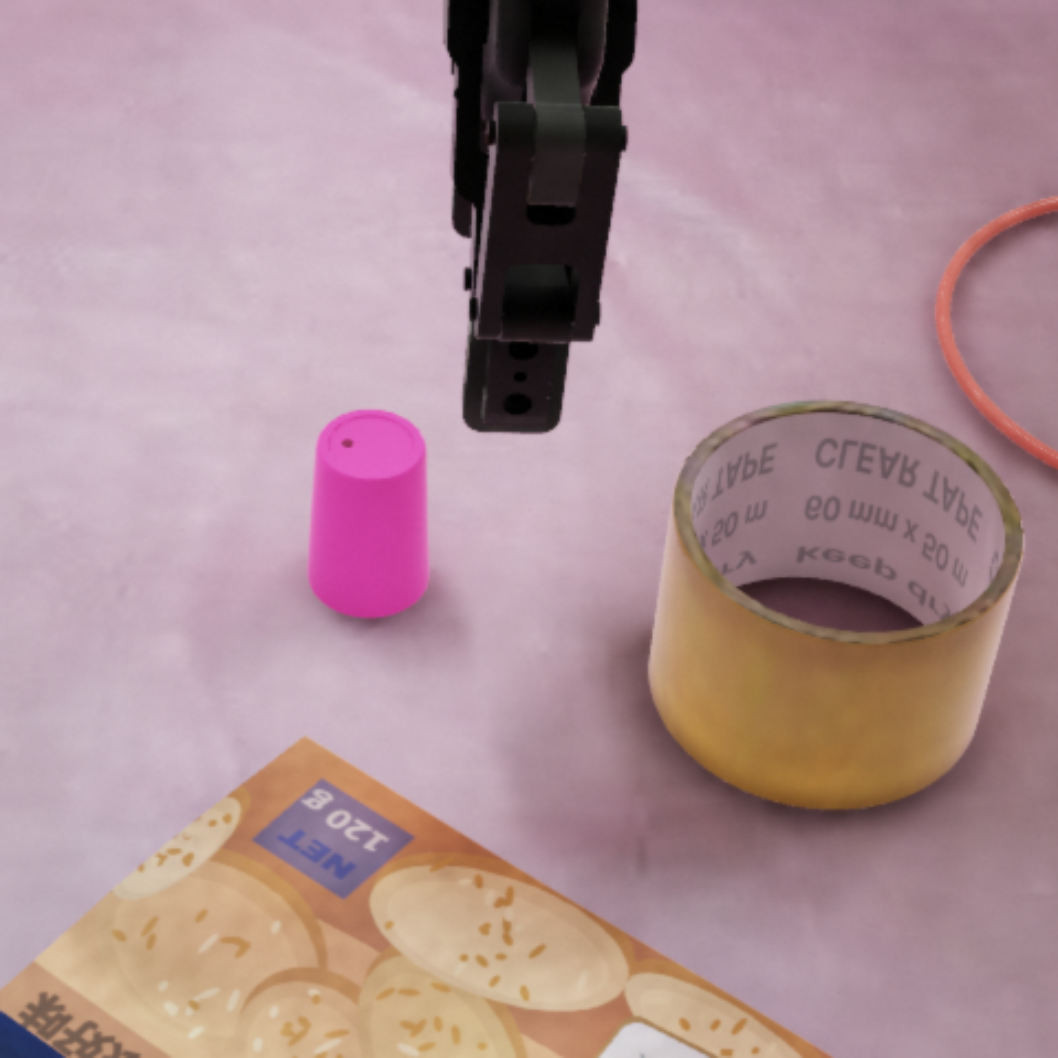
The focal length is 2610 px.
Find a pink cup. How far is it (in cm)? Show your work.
Location: (349, 547)
Edge pixels: (368, 409), (368, 616)
Apparent span = 616 - 409 = 207 px
True span ≈ 5.4 cm
Distance = focal length · true span / apparent span = 2610 · 5.4 / 207 = 68.1 cm
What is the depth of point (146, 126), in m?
0.806
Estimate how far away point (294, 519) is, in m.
0.690
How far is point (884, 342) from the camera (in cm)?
76.6
